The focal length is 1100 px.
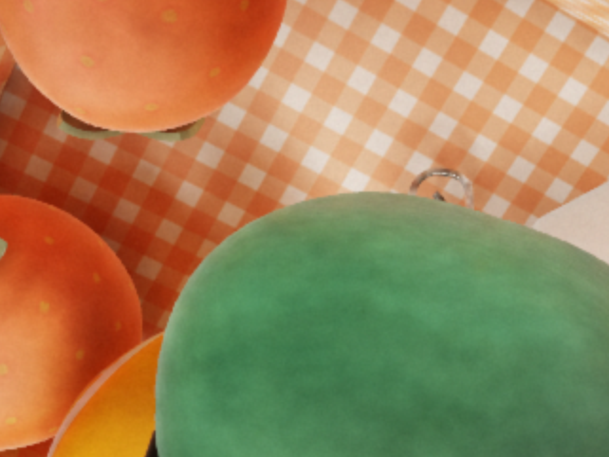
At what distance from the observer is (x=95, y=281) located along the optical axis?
220mm

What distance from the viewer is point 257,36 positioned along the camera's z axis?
0.19 metres

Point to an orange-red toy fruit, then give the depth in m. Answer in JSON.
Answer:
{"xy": [4, 306], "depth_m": 0.206}

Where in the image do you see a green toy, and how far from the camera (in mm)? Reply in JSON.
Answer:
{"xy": [486, 435], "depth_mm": 97}

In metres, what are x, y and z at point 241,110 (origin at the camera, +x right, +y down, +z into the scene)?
(-0.014, -0.026, 0.245)

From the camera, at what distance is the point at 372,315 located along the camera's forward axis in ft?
0.34

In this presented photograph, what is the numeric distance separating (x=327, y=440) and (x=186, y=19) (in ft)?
0.31

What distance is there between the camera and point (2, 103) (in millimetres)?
245

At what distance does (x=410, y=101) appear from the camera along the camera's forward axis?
0.24 meters

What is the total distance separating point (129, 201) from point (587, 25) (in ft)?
0.36

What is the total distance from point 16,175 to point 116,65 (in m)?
0.08

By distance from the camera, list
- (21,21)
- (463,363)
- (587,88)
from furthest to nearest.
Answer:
(587,88), (21,21), (463,363)

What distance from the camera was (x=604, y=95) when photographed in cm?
24.2

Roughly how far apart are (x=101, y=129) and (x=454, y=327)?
12.5 cm

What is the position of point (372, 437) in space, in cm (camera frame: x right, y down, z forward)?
(0.6, 1.9, 10.1)

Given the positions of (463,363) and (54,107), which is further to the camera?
(54,107)

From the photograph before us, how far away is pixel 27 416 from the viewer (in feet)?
0.70

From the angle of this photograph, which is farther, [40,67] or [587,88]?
[587,88]

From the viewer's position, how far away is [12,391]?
20.9 centimetres
